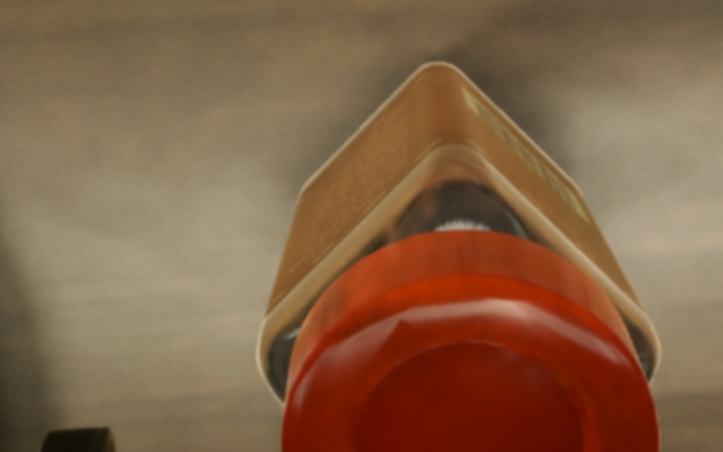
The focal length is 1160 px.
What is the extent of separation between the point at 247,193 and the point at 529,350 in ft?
0.381

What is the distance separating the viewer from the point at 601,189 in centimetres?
23.1

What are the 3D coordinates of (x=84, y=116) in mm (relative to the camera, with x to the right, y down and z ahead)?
(-55, -22, 230)

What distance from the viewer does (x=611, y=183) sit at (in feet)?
0.757

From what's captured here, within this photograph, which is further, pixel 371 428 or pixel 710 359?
pixel 710 359

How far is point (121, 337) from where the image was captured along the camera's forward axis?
24.4 cm

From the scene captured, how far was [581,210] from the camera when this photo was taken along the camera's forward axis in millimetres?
200

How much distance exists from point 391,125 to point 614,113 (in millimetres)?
53

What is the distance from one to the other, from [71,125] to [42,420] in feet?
0.217

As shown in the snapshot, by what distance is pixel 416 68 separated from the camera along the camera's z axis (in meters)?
0.225

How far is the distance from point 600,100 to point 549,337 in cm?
10.9

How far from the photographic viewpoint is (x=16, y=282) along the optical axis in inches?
9.49

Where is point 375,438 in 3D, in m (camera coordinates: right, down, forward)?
(0.002, 0.024, 0.133)

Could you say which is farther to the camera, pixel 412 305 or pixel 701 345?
pixel 701 345

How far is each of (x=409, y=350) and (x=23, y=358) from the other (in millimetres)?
142

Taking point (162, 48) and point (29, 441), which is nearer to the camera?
point (162, 48)

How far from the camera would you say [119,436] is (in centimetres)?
25.1

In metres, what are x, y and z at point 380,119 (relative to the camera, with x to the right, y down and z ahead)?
(0.004, -0.020, 0.213)

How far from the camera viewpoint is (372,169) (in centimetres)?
18.2

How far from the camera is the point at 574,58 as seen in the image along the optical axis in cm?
22.3

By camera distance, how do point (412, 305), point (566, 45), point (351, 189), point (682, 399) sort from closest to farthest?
point (412, 305) < point (351, 189) < point (566, 45) < point (682, 399)

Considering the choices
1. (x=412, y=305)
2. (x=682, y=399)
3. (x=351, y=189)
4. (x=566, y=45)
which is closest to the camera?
(x=412, y=305)

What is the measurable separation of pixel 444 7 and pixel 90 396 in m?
0.111
